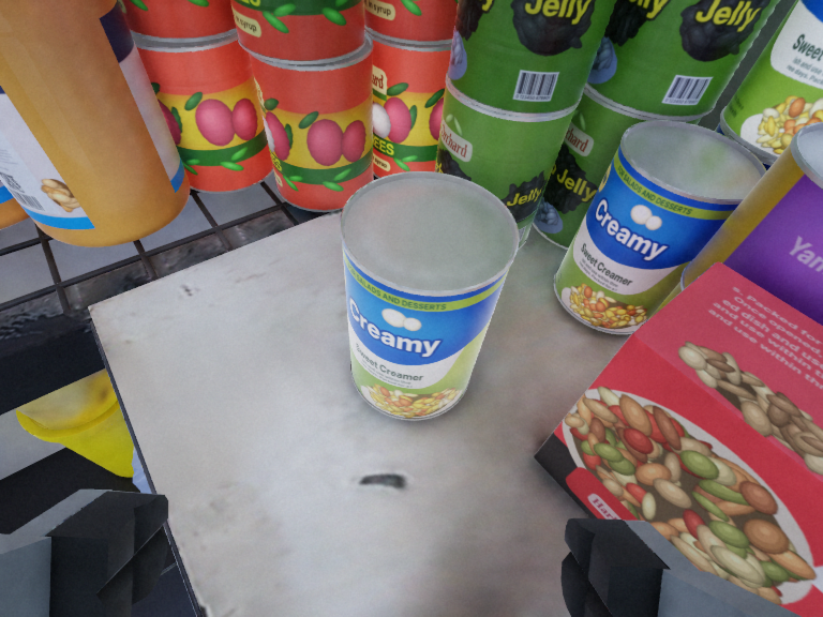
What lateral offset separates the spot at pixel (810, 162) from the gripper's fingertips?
16 centimeters to the right

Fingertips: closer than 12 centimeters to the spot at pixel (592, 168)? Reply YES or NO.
NO

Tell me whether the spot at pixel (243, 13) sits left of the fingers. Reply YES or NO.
YES

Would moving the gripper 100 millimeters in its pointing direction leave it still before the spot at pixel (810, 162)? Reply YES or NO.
NO

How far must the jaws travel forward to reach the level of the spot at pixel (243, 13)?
18 centimeters

